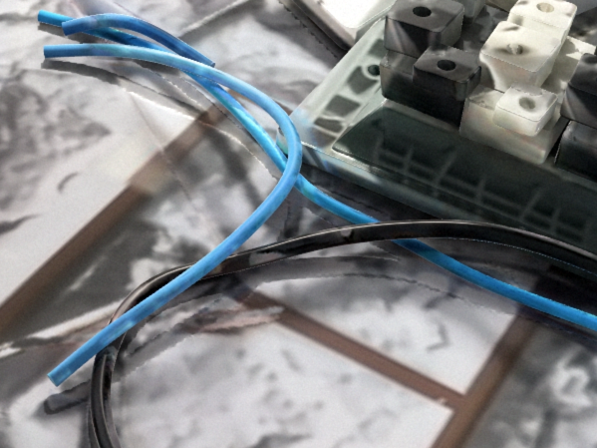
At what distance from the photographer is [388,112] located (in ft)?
1.06

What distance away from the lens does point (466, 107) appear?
312mm

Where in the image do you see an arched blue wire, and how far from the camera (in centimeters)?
(292, 174), 31.2 centimeters

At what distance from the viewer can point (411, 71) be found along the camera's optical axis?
316 mm

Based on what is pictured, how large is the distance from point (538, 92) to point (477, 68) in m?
0.01

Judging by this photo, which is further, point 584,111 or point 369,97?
point 369,97

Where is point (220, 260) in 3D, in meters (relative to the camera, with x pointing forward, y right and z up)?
(0.293, -0.017, -0.008)

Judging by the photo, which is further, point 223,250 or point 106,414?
point 223,250

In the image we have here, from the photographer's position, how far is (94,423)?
26.5 cm

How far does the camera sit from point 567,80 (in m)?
0.32

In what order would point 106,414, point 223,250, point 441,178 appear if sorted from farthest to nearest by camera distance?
point 441,178
point 223,250
point 106,414

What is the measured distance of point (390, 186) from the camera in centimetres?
32.0

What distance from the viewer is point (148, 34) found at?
1.151 ft

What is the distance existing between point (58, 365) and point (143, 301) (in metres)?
0.02

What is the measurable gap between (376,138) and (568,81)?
46 millimetres

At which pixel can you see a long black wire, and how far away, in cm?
[543, 243], 30.0 cm

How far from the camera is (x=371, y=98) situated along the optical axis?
13.37 inches

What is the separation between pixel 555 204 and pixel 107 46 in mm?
118

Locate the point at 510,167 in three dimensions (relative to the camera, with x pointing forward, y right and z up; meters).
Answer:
(0.315, 0.049, 0.013)
